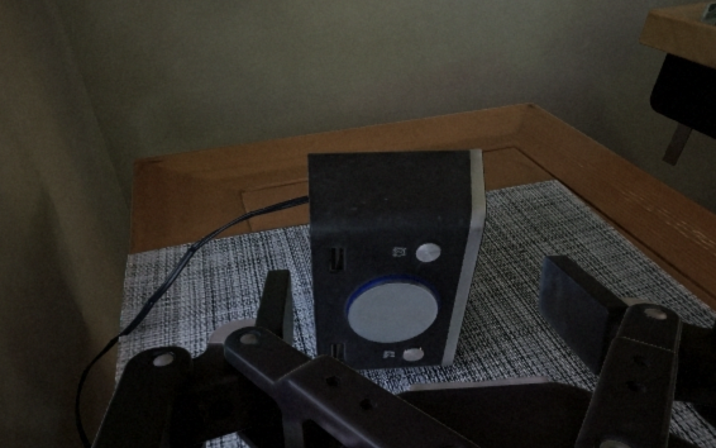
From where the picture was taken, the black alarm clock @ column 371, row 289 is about 0.19 meters away.
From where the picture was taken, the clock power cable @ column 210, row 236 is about 0.24 meters away.
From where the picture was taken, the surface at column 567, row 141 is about 0.45 meters away.
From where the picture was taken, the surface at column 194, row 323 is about 0.26 meters away.
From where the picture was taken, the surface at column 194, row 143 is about 0.71 meters away.
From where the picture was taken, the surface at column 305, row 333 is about 0.26 meters away.
